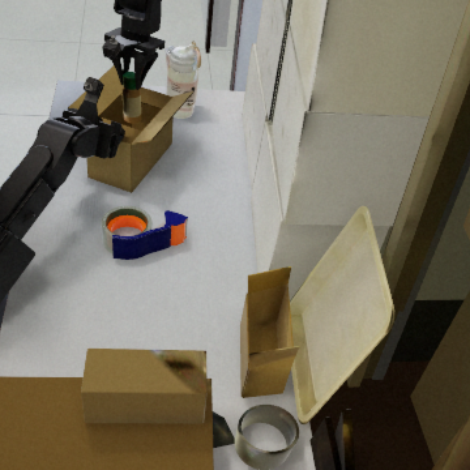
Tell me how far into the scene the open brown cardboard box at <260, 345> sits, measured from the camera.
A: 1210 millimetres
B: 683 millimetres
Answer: A
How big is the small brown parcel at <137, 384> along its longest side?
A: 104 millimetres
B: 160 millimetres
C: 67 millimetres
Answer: B
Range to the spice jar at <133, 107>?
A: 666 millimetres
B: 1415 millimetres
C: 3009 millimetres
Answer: B
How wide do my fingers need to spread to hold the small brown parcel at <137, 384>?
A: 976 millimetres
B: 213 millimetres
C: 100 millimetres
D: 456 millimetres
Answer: C
